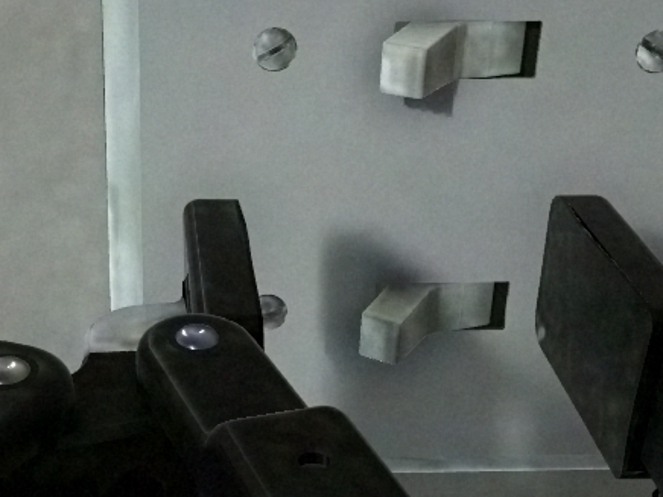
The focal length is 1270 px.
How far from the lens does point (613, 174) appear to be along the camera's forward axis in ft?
0.71

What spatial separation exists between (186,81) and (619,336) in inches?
3.30

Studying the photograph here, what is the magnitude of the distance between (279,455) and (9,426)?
0.03 metres

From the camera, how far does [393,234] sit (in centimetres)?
21.6

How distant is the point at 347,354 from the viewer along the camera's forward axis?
0.737 feet

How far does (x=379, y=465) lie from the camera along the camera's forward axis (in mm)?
99

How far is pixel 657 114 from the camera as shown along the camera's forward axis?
213mm

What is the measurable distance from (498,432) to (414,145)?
5.9 centimetres

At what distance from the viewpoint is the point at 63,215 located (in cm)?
21.1

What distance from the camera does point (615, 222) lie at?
16.3 centimetres

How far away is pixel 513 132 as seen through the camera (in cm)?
21.1

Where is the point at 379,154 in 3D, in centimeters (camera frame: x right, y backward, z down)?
(0.8, -21.0, -1.5)

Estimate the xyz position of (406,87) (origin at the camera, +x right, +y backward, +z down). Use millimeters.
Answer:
(11, -193, -24)

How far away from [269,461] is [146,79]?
0.11 m
